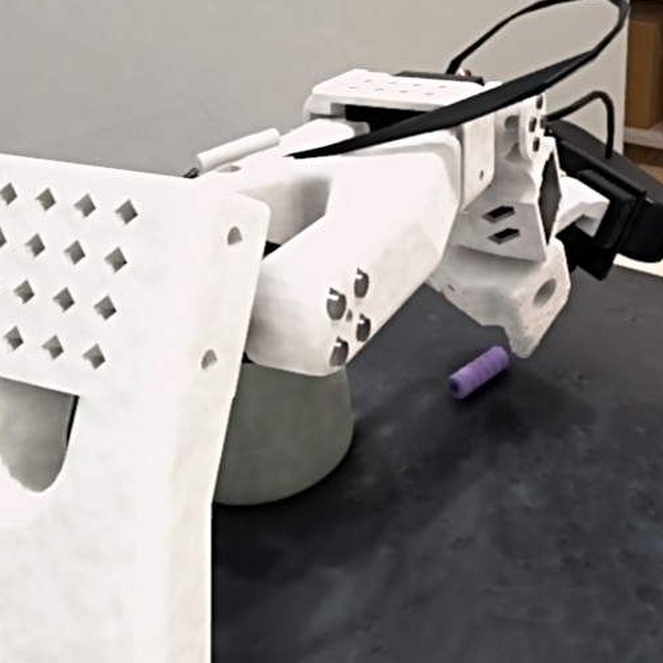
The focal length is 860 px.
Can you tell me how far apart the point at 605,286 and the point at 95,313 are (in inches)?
17.11

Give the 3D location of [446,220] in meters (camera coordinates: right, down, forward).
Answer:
(0.030, -0.029, 0.220)

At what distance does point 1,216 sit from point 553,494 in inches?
11.67

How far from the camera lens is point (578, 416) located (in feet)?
1.404

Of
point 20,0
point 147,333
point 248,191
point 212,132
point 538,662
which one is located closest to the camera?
point 147,333

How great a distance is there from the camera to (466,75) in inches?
11.30

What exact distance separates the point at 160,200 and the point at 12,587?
0.063 metres

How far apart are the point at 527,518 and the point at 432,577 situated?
50mm

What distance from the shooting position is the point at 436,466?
16.28 inches

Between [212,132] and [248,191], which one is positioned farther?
[212,132]

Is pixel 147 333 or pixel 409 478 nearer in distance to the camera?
pixel 147 333

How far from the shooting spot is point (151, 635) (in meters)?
0.137

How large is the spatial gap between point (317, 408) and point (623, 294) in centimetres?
22.6

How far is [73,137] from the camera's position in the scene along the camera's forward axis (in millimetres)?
510

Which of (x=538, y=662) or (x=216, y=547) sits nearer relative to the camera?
(x=538, y=662)

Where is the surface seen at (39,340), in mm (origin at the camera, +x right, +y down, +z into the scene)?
(-46, 1, 147)

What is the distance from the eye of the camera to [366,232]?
17.5 centimetres

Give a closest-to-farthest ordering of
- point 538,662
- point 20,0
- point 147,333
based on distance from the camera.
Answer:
point 147,333 → point 538,662 → point 20,0

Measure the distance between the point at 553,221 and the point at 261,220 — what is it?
188mm

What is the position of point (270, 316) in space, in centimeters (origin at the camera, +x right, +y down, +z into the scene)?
(-1.1, -0.3, 16.1)

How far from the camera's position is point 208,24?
55.2 cm

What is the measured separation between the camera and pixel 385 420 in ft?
1.465

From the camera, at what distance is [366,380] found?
1.563 ft
